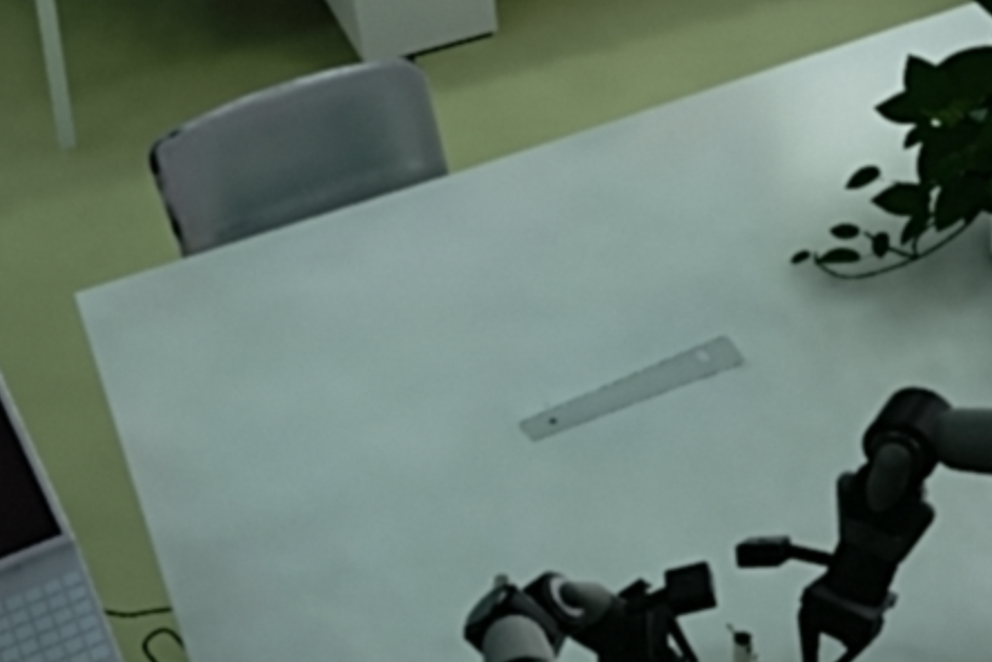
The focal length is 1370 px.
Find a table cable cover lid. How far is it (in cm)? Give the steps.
Position in the image: (672, 371)
Opposite edges: (521, 428), (737, 348)
Size in the image = √((737 − 521)² + (428 − 348)²) = 230 px
Real size ≈ 29.5 cm
Distance from the camera = focal length × real size / size in the image = 1370 × 29.5 / 230 = 175.7 cm
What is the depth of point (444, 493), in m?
1.600
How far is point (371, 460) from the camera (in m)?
1.657
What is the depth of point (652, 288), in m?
1.830
